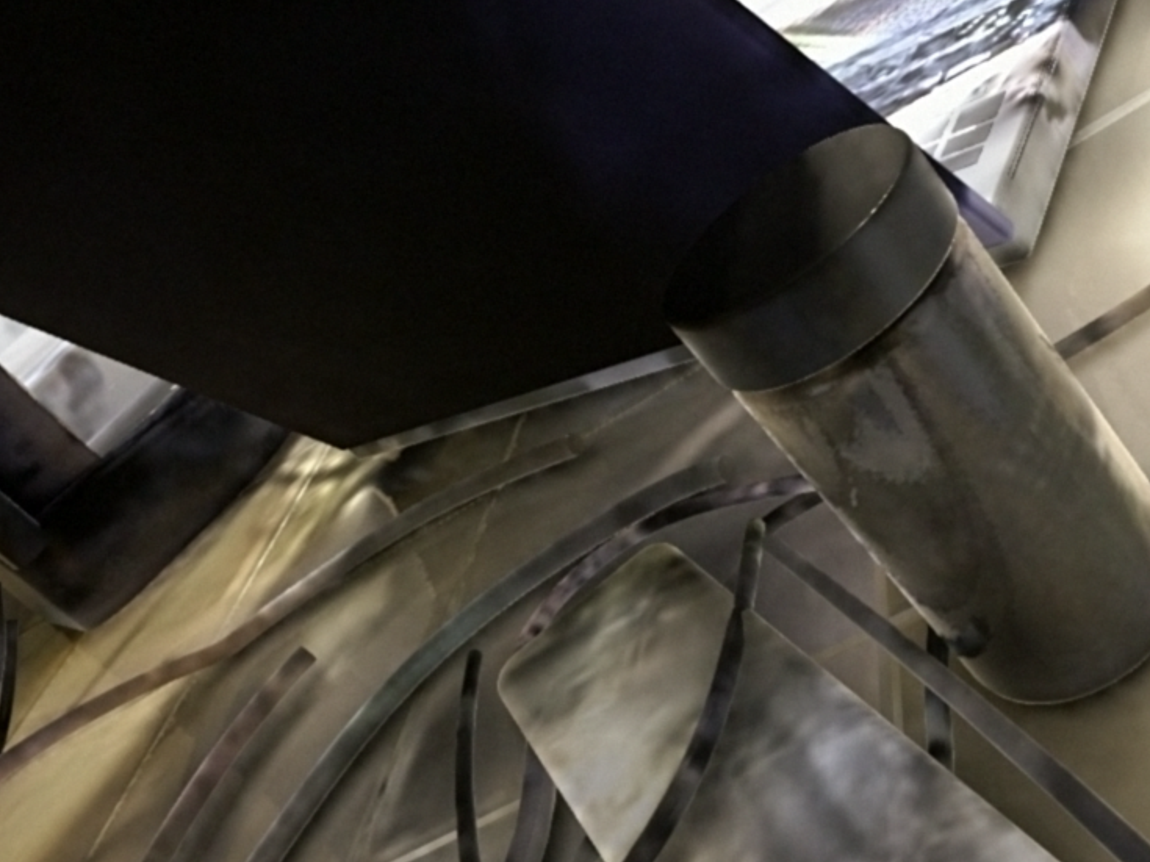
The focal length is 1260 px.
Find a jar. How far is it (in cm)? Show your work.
Location: (1047, 523)
Edges: (838, 516), (1048, 338)
Apparent span = sqrt((1048 - 838)^2 + (516 - 338)^2) = 275 px
Real span ≈ 4.3 cm
Depth = focal length * real span / apparent span = 1260 * 4.3 / 275 = 19.7 cm
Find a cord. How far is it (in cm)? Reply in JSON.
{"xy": [488, 482], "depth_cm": 42.6}
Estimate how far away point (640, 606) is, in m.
0.26
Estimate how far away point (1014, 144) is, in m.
0.34
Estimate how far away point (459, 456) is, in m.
0.48
